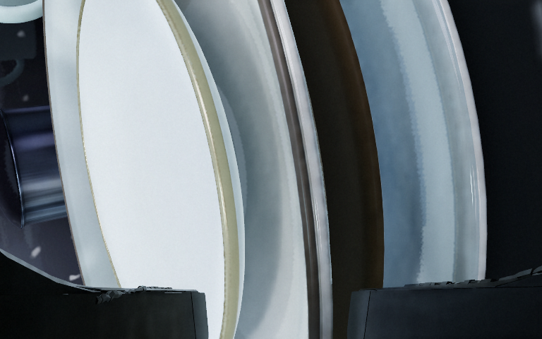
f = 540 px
fingers closest to the surface at (219, 275) or the surface at (333, 243) - The surface at (333, 243).
the surface at (284, 315) depth along approach from the jaw tips - 1.4 inches.
end effector centering move for the surface at (284, 315) - 0.1 inches right and 1.7 inches down.
